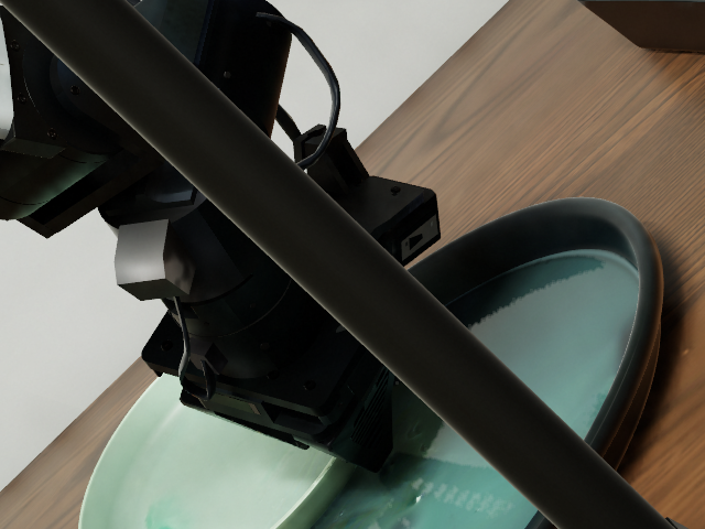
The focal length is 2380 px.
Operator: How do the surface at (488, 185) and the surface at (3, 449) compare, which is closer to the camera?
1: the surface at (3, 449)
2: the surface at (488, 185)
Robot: 2
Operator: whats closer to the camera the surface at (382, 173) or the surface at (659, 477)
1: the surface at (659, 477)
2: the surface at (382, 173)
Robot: 1
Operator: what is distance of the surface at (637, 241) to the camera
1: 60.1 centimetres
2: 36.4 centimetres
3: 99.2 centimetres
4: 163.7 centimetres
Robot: 3
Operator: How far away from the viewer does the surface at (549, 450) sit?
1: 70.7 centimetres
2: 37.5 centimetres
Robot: 1
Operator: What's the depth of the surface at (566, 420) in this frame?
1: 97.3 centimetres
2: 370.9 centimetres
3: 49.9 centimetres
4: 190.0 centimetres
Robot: 1
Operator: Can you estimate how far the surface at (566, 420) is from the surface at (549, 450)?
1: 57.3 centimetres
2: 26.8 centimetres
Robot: 2
